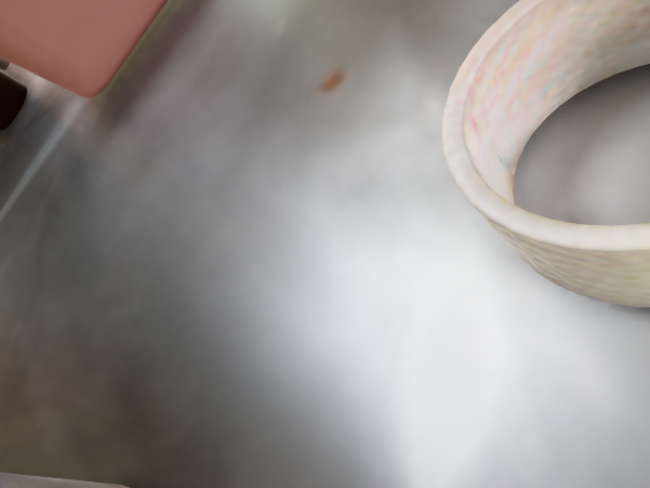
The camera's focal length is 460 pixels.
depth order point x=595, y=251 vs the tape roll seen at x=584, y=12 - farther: tape roll seen at x=584, y=12
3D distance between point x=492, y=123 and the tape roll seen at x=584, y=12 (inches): 1.5
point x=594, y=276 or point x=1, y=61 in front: point x=594, y=276
